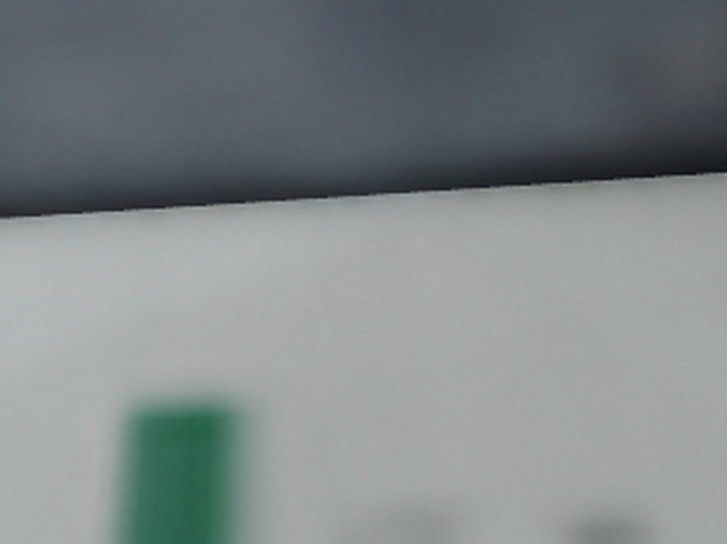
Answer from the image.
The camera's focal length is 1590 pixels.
> Tell me the distance between the point at <81, 264> and the point at <555, 465>.
[A] 2.7 centimetres
[B] 5.2 centimetres
[A] 2.7 centimetres
> The point at <382, 532>: less than 15 centimetres from camera?
[A] Yes
[B] No
[A] Yes
> need distance the point at <687, 176> to the point at <112, 351>
[A] 3.1 centimetres
[B] 2.0 centimetres
[C] 6.8 centimetres
[D] 4.6 centimetres
[A] 3.1 centimetres
> The point at <661, 225> is how far from the camera?
[A] 25.8 centimetres
[B] 11.8 centimetres
[C] 8.0 centimetres
[D] 17.4 centimetres
[C] 8.0 centimetres
> Find the depth of the point at <112, 351>.
[A] 3.7 centimetres
[B] 1.8 centimetres
[C] 15.5 centimetres
[D] 7.5 centimetres
[D] 7.5 centimetres
> Compute the depth of the point at <364, 197> in camera coordinates.
[A] 5.0 centimetres
[B] 13.8 centimetres
[C] 8.3 centimetres
[C] 8.3 centimetres
> So how far away from us is the point at <687, 176> in this picture?
[A] 17.1 centimetres
[B] 8.2 centimetres
[C] 73.9 centimetres
[D] 35.6 centimetres
[B] 8.2 centimetres
> In this photo, does the point at <81, 264> lie less than 20 centimetres from the point the shot was taken from?
[A] Yes
[B] No
[A] Yes
